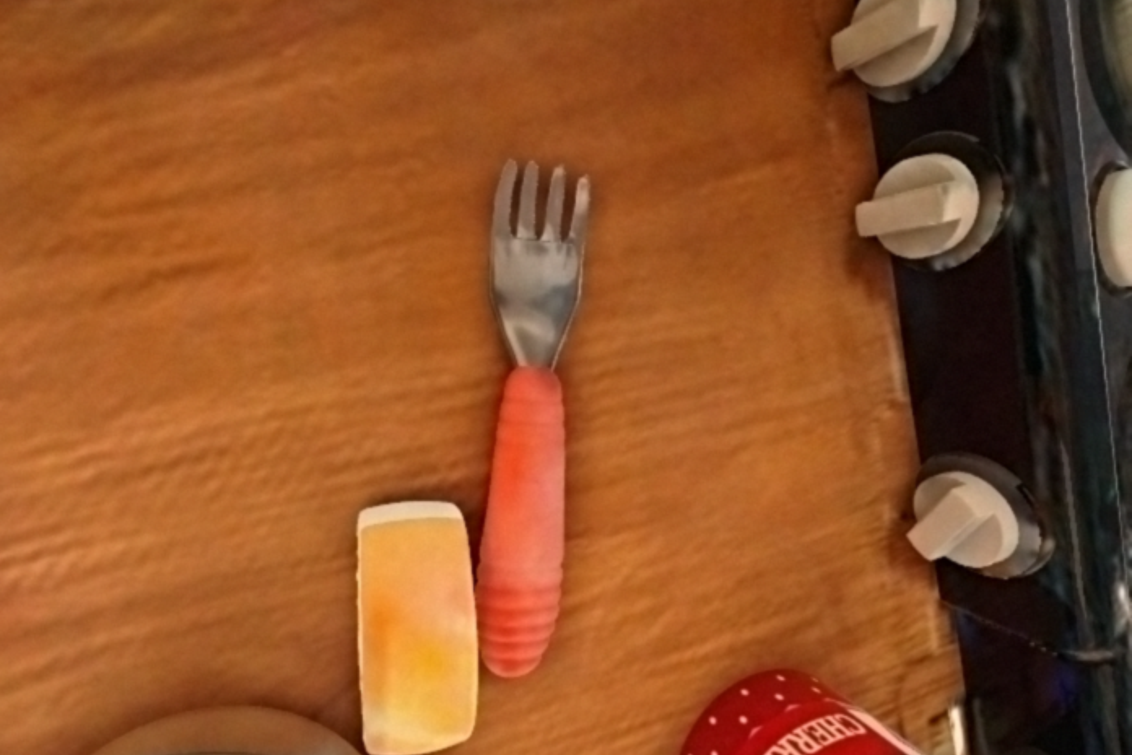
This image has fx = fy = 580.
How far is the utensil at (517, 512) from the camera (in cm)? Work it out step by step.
True span: about 11.4 cm
Endpoints: (505, 676), (538, 237)
Span in the image = sqrt((538 - 505)^2 + (676 - 237)^2) = 440 px
Depth = focal length * true span / span in the image = 580 * 11.4 / 440 = 15.0 cm
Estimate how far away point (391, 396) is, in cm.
14.9
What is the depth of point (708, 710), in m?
0.177
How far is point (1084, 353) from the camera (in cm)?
14.8
